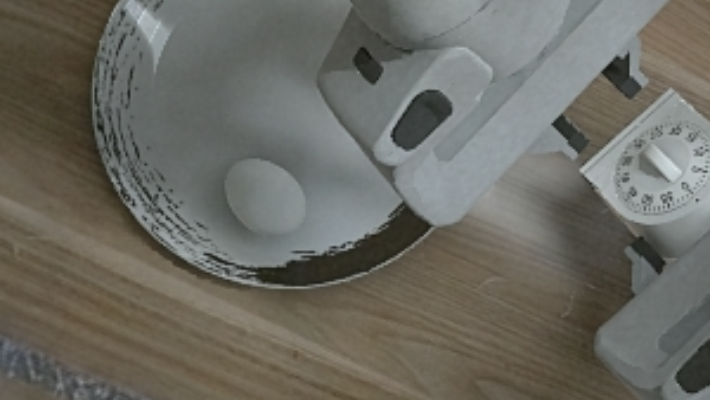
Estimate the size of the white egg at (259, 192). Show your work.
Real span ≈ 5.8 cm
Opposite edges: (233, 165), (296, 229)
Span in pixels = sqrt((296 - 233)^2 + (229 - 165)^2) = 90 px
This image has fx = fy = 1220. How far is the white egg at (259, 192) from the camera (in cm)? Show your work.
Distance = focal length * real span / span in pixels = 1220 * 5.8 / 90 = 78.6 cm
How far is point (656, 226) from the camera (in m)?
0.711
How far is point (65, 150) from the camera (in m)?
0.803
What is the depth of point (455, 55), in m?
0.522
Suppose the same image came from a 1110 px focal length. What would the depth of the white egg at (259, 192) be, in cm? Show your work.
Distance = focal length * real span / span in pixels = 1110 * 5.8 / 90 = 71.5 cm
